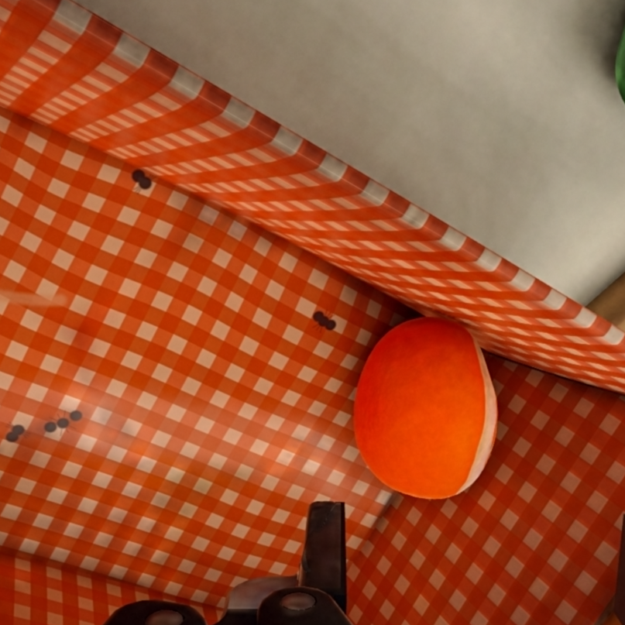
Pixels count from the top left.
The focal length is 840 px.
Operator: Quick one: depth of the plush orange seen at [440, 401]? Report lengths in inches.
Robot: 9.3 inches.
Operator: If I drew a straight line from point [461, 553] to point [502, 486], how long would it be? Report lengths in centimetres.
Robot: Estimated: 2.6 centimetres.
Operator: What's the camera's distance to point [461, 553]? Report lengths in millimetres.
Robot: It's about 272 millimetres away.
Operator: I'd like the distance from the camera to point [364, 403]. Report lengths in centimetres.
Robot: About 25.1 centimetres.
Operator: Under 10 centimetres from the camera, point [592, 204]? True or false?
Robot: False
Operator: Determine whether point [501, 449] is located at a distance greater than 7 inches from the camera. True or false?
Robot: True
